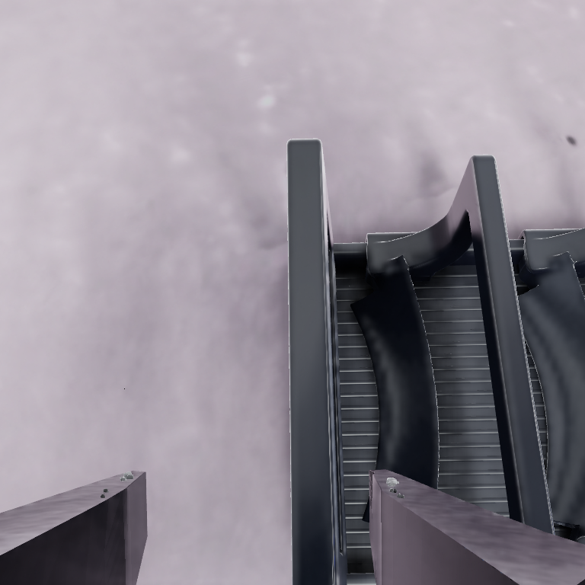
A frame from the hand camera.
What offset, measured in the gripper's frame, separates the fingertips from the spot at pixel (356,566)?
2.4cm to the right, 5.9cm down and 9.9cm forward
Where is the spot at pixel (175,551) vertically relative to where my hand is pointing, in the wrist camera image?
6.1cm down
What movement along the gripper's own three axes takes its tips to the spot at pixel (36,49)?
10.5cm to the left, 11.6cm up and 21.2cm forward
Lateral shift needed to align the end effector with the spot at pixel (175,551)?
3.1cm to the left
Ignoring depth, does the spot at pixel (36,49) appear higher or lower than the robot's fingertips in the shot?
higher
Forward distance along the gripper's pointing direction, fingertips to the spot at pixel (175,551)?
about 11.1cm
